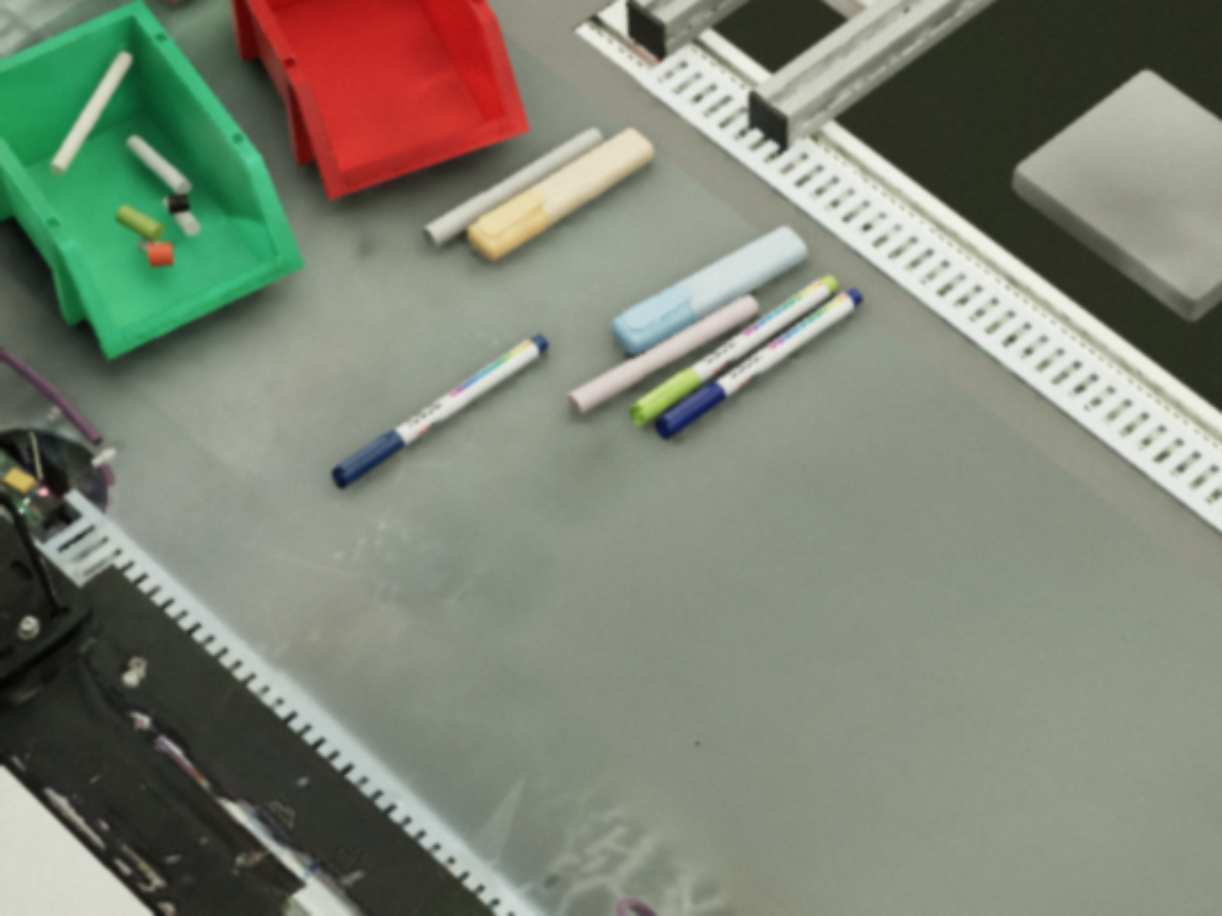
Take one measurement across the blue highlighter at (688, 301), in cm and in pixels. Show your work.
True size ≈ 12.0 cm
Opposite edges: (618, 340), (801, 240)
Size in pixels = √((801 - 618)² + (340 - 240)²) = 209 px
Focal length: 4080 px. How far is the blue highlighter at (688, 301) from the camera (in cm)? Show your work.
Depth = focal length · true size / size in pixels = 4080 · 12.0 / 209 = 234.3 cm
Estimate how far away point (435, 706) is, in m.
2.065
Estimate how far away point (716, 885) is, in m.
1.998
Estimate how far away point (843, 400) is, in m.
2.187
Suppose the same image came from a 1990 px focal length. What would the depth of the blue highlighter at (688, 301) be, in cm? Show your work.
Depth = focal length · true size / size in pixels = 1990 · 12.0 / 209 = 114.3 cm
